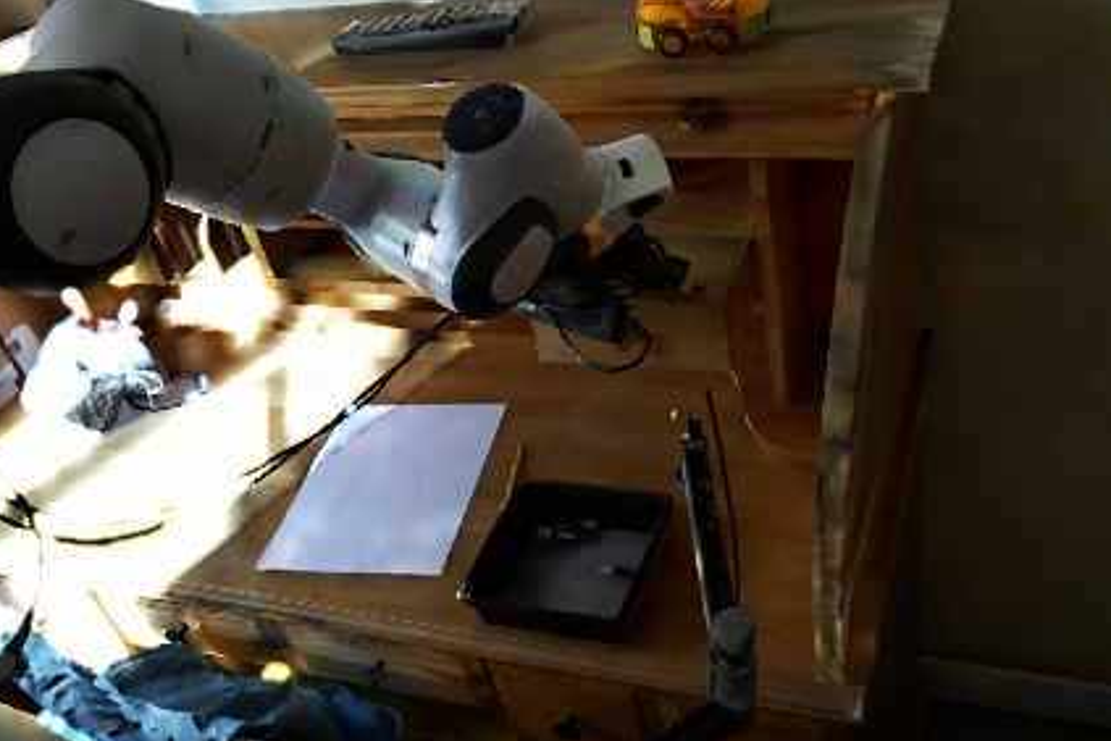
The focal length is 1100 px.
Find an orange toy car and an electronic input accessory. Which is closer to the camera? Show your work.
Orange toy car: at (692, 14), depth ≈ 98.0 cm
Electronic input accessory: at (434, 38), depth ≈ 111.5 cm
Depths: 98.0 < 111.5
Answer: orange toy car
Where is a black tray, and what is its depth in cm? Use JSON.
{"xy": [576, 595], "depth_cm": 108.2}
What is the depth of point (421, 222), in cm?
86.6
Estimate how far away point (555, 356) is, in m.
1.122
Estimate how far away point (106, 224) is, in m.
0.518
